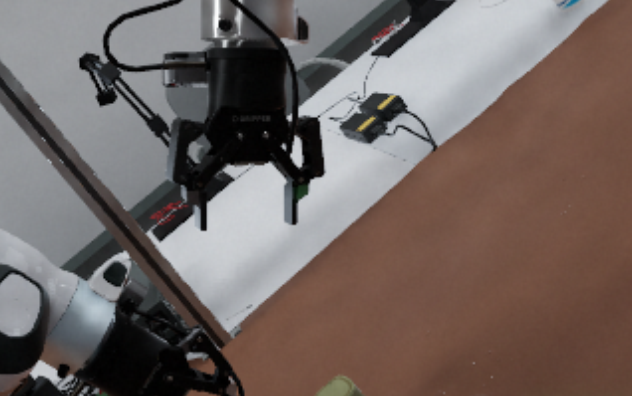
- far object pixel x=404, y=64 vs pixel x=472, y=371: pixel x=404, y=64
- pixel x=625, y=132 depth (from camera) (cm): 129
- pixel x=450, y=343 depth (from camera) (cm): 115
